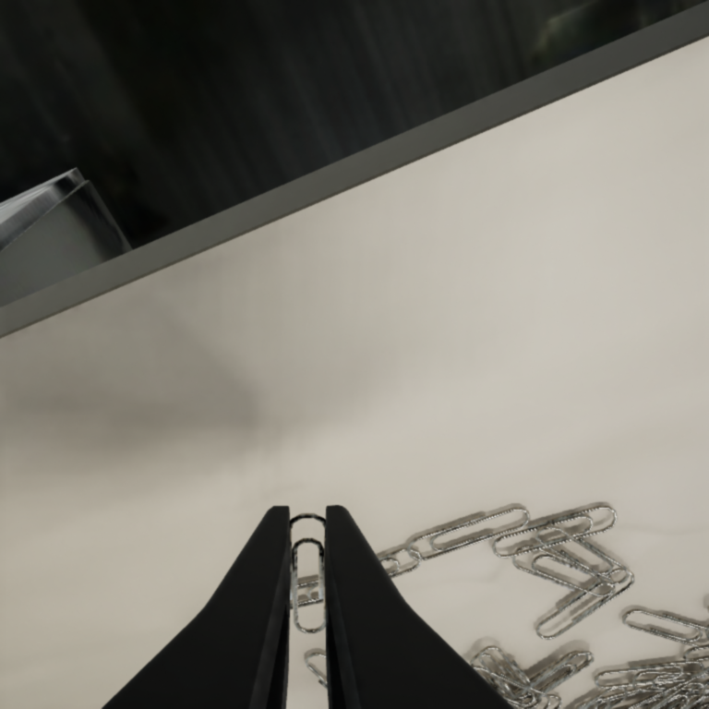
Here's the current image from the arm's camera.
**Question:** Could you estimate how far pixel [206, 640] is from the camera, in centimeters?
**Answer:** 6.6

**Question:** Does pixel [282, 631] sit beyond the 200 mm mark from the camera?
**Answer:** no

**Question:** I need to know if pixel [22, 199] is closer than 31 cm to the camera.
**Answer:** no

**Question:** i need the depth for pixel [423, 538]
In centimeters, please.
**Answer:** 14.6

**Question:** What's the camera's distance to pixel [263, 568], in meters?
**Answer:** 0.083

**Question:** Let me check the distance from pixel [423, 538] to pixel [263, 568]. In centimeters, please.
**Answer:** 7.0

